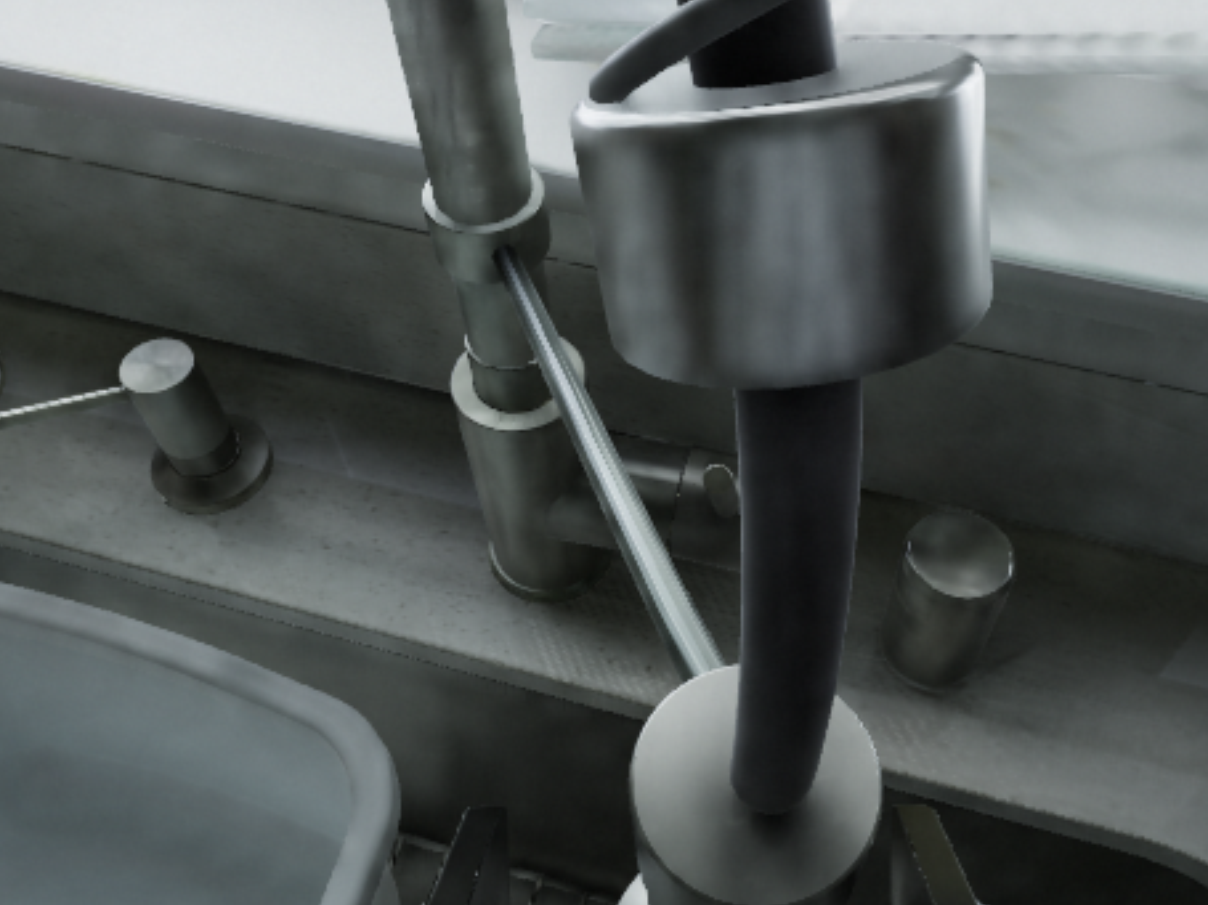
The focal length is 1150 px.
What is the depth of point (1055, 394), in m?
0.438
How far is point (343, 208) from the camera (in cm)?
47.0
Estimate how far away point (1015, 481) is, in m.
0.486
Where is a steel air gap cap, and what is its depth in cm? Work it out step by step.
Location: (933, 598)
Edge pixels: (895, 574), (995, 620)
Size in pixels = √((995 - 895)² + (620 - 574)²) = 110 px
Actual size ≈ 4.0 cm
Distance = focal length · actual size / size in pixels = 1150 · 4.0 / 110 = 41.8 cm
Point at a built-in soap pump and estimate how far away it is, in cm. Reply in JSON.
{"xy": [200, 423], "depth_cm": 48.3}
